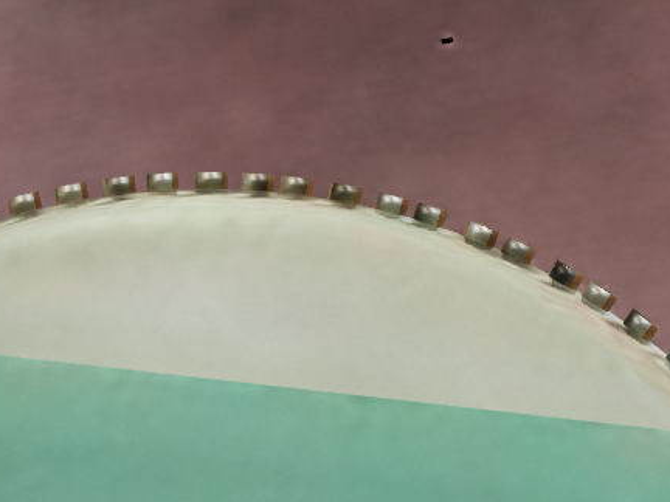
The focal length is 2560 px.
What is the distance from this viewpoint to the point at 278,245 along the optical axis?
0.406m

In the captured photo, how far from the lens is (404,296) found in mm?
401

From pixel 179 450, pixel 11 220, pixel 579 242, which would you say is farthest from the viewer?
pixel 579 242

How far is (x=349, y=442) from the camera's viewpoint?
1.270 feet

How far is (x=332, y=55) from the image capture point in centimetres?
57.5

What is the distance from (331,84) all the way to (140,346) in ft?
0.604

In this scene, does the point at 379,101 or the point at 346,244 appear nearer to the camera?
the point at 346,244

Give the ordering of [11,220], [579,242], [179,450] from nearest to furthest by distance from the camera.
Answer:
[179,450] → [11,220] → [579,242]

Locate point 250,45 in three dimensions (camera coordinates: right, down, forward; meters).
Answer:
(-0.019, -0.046, 0.577)

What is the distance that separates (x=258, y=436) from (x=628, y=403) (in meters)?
0.057

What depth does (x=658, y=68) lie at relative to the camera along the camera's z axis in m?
0.572

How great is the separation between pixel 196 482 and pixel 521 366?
2.10 inches

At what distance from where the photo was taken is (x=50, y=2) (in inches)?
22.99

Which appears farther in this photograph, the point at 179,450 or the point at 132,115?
the point at 132,115

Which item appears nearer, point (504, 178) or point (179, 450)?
point (179, 450)

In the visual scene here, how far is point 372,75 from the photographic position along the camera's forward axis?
1.879 feet

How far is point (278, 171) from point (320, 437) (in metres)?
0.180

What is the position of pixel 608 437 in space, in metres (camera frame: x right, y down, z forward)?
(0.041, 0.028, 0.387)

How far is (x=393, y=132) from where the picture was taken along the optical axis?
22.25 inches

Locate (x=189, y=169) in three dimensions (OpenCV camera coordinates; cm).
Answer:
(-3.2, -1.8, 56.2)

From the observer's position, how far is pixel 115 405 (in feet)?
1.283

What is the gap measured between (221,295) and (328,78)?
7.00 inches
